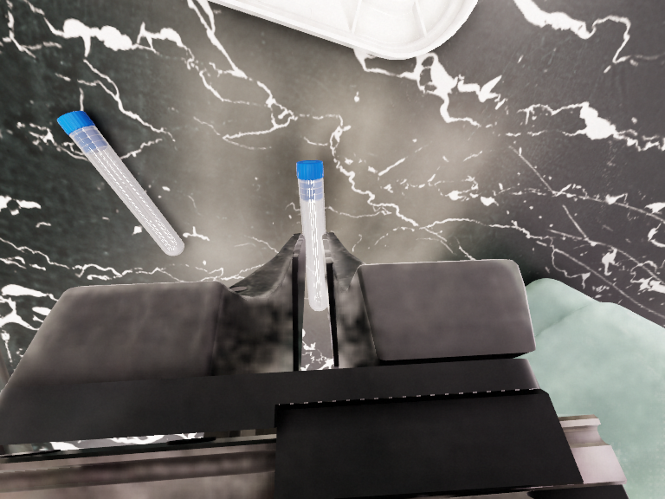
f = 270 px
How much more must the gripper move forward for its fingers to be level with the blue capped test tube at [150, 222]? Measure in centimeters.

1.6 centimeters.

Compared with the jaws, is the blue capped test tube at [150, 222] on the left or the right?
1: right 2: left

2: left

